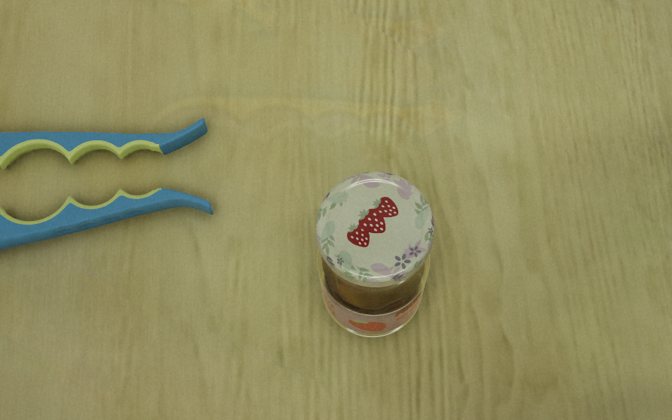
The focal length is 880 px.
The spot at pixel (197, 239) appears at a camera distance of five hundred seventy-one millimetres.
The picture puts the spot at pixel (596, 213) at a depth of five hundred seventy millimetres.
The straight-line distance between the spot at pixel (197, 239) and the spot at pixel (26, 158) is one hundred thirty-one millimetres.
